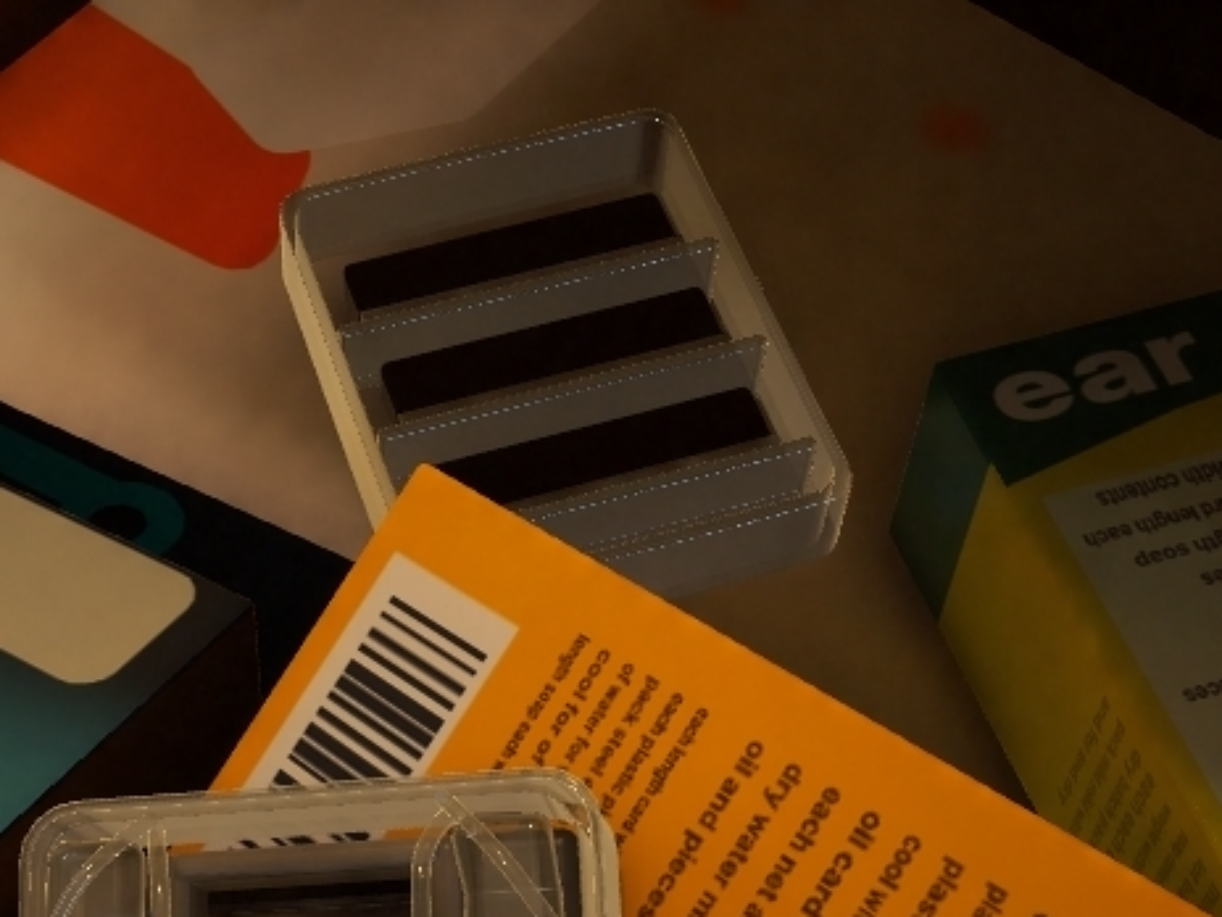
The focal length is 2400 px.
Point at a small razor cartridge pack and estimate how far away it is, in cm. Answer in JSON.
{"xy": [493, 370], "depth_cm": 23.3}
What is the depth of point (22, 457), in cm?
23.1
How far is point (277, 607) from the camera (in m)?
0.215
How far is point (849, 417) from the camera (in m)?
0.239
